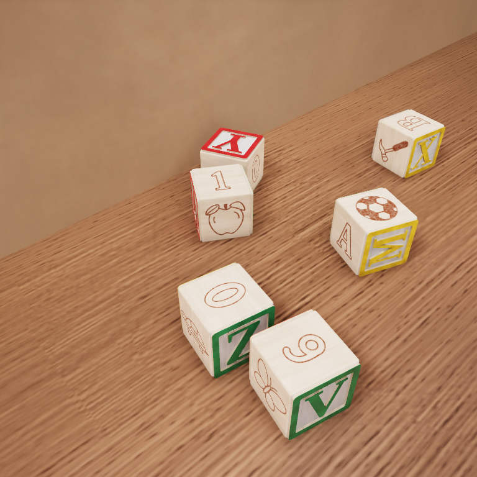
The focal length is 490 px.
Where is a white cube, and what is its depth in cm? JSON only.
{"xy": [284, 359], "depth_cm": 17.3}
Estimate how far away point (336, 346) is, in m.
0.177
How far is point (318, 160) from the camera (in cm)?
33.1
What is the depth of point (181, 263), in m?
0.254
